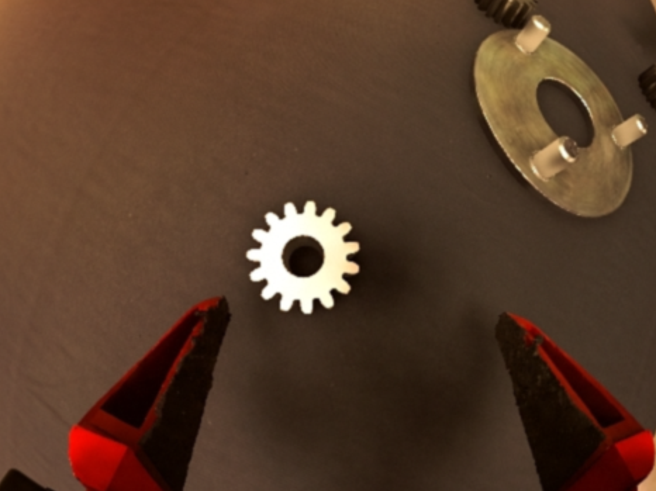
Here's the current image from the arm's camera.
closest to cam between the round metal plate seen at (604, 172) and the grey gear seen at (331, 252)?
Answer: The grey gear.
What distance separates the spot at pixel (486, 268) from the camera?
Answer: 14.4 cm.
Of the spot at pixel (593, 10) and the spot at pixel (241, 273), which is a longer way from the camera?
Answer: The spot at pixel (593, 10).
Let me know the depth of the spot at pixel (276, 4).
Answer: 16.5 cm.
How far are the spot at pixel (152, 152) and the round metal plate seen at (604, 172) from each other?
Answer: 26.5 cm.
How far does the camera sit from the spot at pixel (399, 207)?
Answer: 14.7 cm.
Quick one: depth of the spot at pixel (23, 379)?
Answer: 12.6 cm.
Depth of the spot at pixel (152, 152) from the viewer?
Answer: 14.8 cm.
